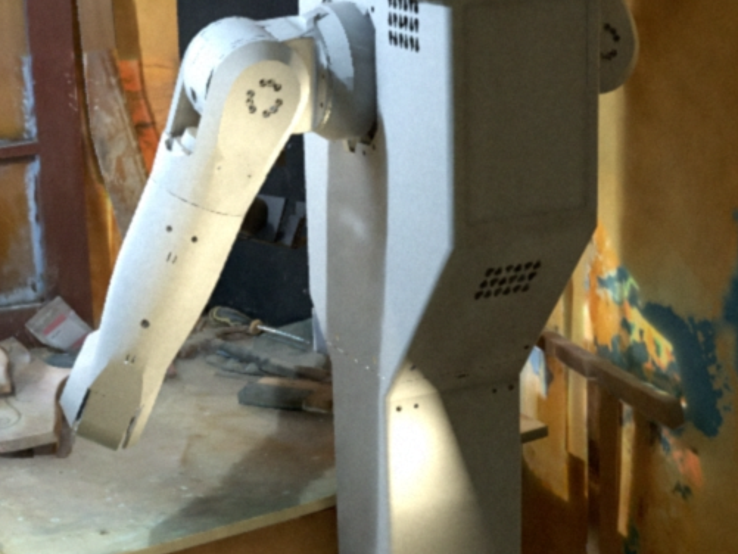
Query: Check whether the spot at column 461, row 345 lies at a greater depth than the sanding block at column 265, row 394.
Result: No.
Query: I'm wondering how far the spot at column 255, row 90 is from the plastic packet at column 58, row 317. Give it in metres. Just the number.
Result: 1.06
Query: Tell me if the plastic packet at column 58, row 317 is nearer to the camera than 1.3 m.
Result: No.
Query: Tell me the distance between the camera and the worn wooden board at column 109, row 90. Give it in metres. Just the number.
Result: 2.86
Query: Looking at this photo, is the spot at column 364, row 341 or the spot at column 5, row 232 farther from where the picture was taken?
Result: spot at column 5, row 232
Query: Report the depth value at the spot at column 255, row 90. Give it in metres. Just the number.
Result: 1.95
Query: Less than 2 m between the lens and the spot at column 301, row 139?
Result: No.
